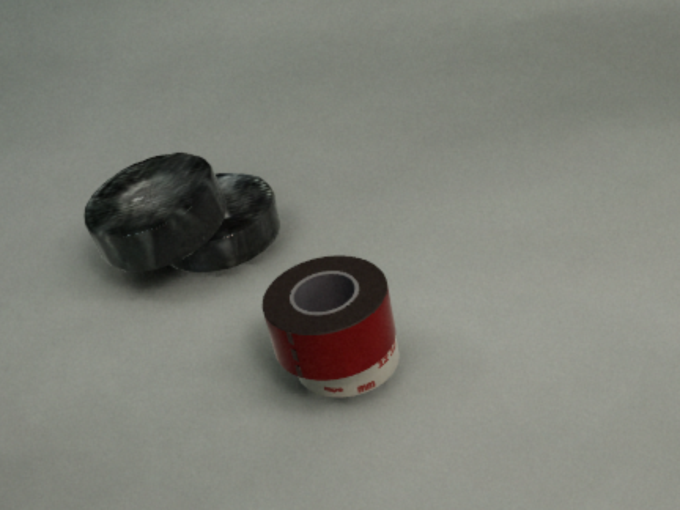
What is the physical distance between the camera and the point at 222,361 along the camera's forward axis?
1.609 ft

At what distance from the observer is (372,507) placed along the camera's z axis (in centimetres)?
40.4

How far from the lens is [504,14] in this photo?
74.3 centimetres

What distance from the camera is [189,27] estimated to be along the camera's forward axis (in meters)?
0.820

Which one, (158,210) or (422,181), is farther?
(422,181)

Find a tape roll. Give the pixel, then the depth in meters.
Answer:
(340, 323), 0.426 meters

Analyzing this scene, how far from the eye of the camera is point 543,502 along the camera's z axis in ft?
1.286

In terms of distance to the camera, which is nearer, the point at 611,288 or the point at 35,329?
the point at 611,288

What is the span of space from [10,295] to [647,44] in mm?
408

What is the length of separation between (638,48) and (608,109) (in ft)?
0.252

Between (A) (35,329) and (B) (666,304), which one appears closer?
(B) (666,304)

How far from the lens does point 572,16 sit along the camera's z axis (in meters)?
0.723

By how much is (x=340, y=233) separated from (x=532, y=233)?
9.9cm

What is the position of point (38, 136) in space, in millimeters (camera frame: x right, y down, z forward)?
(-199, -78, 713)

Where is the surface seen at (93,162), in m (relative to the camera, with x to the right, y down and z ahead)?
(-0.153, -0.057, 0.669)

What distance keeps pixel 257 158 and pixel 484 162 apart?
0.136 meters

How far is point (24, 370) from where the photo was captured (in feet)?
1.672

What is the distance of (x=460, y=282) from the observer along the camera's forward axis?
0.508 metres
